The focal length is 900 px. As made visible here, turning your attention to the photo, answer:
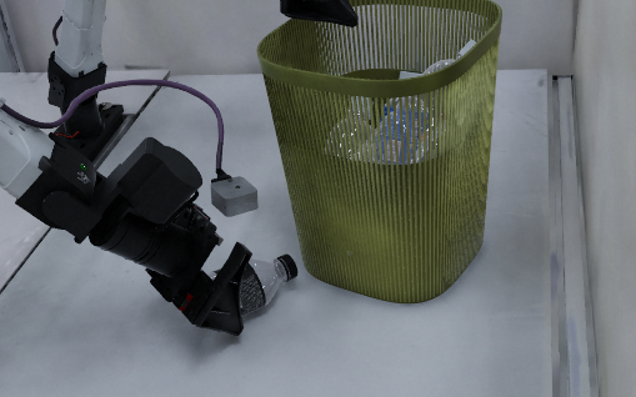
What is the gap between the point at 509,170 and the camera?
1312 millimetres

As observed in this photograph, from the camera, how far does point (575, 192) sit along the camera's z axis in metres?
1.267

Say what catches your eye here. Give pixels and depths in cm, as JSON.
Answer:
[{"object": "olive green bin", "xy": [406, 241], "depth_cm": 101.5}]

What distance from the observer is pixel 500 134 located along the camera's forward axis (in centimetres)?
140.6

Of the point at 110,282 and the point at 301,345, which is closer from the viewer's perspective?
the point at 301,345

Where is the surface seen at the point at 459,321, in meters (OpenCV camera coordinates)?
(0.161, 0.141, 1.037)

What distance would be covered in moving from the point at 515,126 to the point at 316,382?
0.628 metres

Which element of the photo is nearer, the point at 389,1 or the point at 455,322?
the point at 455,322

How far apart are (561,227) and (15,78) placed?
1145mm

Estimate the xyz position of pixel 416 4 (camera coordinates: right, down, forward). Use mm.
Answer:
(120, -237, 1116)

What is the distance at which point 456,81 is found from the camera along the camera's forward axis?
92.9 centimetres

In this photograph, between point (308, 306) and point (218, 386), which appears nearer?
point (218, 386)

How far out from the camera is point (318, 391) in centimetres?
95.9

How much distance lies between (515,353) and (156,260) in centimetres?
40.0

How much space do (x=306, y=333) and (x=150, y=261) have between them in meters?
0.210

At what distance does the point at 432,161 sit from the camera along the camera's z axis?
3.155ft

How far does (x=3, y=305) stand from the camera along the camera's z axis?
1.145 m

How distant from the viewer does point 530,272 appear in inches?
43.42
